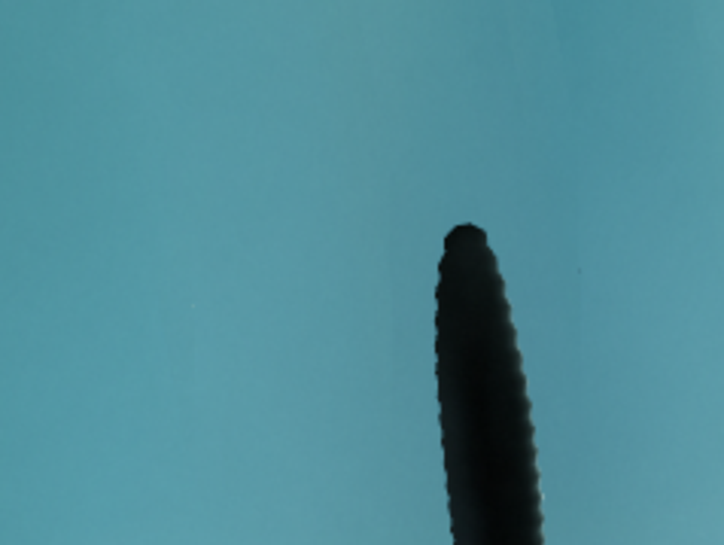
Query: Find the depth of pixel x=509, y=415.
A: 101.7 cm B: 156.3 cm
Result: A
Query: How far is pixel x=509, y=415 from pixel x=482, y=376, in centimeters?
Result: 0.8 cm
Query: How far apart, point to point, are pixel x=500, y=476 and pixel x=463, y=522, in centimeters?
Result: 1.0 cm
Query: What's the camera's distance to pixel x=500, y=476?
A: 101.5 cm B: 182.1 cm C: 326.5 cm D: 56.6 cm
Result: A
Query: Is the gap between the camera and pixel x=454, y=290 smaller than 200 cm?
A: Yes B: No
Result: A
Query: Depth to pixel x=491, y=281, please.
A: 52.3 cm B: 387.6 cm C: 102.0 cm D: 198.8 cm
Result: C
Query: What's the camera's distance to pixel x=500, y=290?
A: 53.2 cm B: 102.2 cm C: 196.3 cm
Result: B
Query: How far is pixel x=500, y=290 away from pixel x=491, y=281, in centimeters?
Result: 0.3 cm
